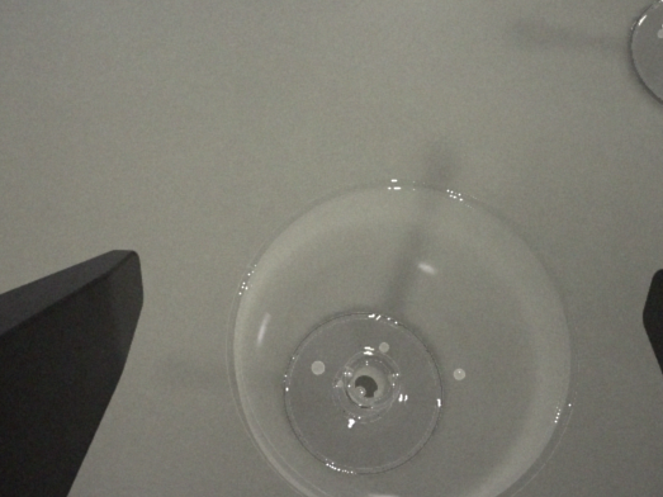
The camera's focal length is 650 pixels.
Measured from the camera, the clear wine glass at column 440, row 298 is 15cm away.
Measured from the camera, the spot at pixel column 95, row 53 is 26cm away.
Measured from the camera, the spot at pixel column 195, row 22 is 27cm away.
